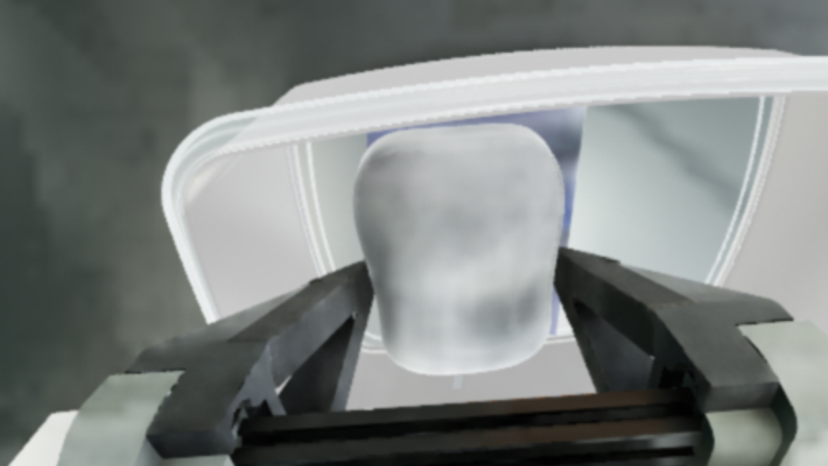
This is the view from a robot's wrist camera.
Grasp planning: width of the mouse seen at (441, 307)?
0.057 metres
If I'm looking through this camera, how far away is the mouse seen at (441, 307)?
0.131 metres
